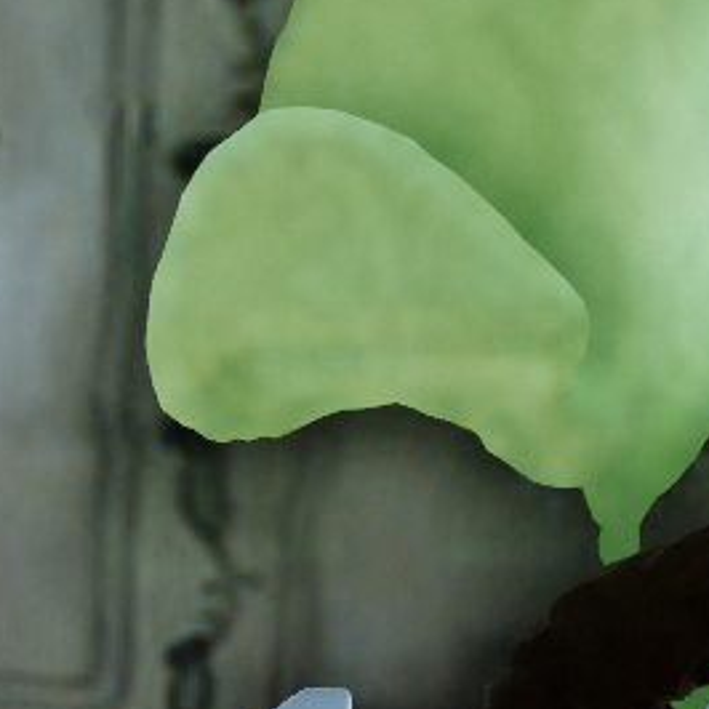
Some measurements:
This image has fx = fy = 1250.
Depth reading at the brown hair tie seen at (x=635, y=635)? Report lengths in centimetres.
8.7 centimetres
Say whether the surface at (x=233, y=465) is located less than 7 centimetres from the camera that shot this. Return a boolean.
false
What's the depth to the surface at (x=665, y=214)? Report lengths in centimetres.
9.5 centimetres
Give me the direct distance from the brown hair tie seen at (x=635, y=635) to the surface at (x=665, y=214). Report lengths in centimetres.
3.1 centimetres
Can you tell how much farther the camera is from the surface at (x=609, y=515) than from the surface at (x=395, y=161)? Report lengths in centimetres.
2.5 centimetres
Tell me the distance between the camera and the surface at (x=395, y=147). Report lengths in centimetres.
8.2 centimetres
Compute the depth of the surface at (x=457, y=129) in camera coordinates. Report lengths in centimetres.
9.7 centimetres
